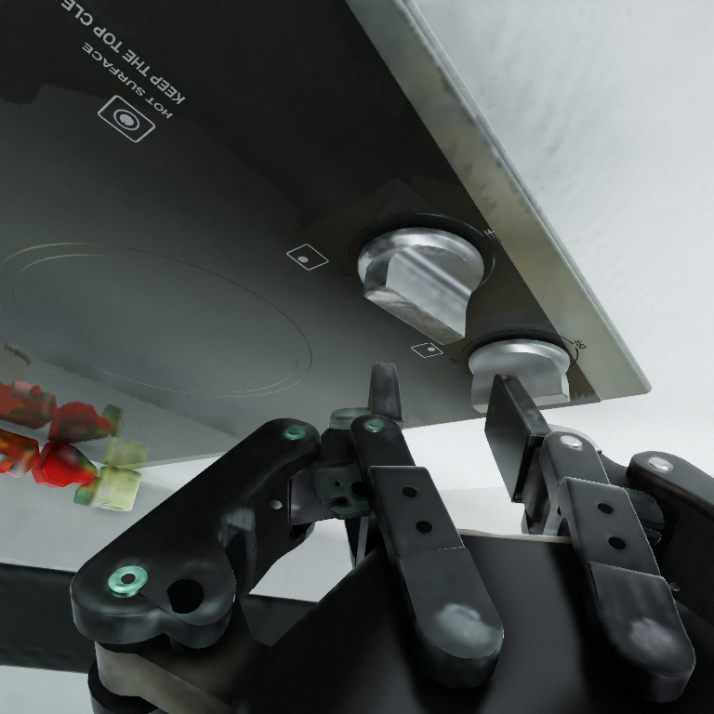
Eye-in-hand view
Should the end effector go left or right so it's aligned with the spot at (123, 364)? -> I'm going with left.
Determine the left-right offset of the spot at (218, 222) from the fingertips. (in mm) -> 72 mm to the left, roughly.
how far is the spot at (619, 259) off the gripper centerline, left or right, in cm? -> Something like 5.9 cm to the right.
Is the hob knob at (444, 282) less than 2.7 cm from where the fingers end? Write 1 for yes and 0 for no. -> 0
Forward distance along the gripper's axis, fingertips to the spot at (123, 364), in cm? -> Around 11.1 cm forward.
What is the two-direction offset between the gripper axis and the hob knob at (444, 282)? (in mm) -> Move the gripper 2 mm to the right and 34 mm up.
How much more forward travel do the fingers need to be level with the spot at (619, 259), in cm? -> 2.2 cm along the approach axis.
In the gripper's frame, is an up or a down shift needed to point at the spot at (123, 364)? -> For pointing at the spot at (123, 364), the required vertical shift in the gripper frame is down.
